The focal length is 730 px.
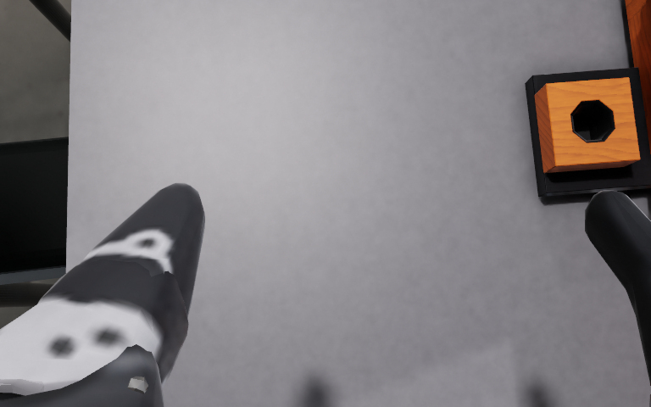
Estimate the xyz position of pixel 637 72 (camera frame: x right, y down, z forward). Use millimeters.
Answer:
(125, -53, 294)

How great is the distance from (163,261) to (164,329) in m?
0.01

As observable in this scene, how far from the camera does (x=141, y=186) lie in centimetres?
29.9

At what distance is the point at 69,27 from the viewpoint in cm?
101.9

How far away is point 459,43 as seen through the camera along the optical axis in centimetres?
30.7

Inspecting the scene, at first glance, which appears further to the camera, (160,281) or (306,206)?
(306,206)

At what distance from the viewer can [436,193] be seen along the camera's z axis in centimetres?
29.9

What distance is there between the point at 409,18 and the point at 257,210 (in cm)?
10.3

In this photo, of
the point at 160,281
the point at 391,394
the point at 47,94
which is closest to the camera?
the point at 160,281

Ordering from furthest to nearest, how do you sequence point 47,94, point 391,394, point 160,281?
point 47,94 > point 391,394 > point 160,281

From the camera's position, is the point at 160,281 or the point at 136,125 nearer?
the point at 160,281

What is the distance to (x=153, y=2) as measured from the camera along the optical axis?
1.013 ft

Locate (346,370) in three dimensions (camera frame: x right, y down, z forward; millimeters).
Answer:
(8, 66, 290)

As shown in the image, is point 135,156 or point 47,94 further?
point 47,94

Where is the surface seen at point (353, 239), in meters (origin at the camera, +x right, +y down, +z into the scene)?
(0.011, 0.015, 0.296)

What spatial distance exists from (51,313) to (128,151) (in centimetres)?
20.8

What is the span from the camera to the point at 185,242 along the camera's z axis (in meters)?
0.12

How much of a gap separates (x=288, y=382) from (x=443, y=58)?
147 mm

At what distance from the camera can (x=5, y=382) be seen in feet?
0.30

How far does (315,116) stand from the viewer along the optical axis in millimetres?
303

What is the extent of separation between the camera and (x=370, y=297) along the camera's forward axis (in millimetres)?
293

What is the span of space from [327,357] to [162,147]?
0.357 feet

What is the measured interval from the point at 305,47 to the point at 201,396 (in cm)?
14.8
